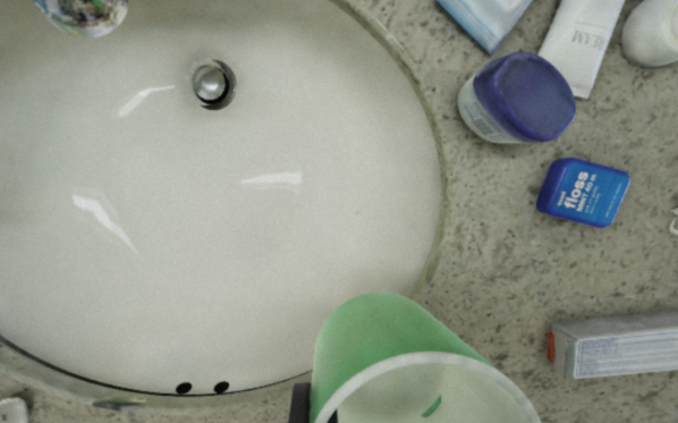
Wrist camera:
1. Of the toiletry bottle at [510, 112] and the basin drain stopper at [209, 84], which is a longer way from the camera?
the basin drain stopper
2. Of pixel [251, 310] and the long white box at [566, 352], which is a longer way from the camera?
pixel [251, 310]
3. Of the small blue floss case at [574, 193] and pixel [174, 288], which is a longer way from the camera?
pixel [174, 288]
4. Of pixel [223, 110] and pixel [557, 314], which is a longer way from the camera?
pixel [223, 110]
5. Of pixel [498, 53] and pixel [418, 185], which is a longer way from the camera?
pixel [418, 185]
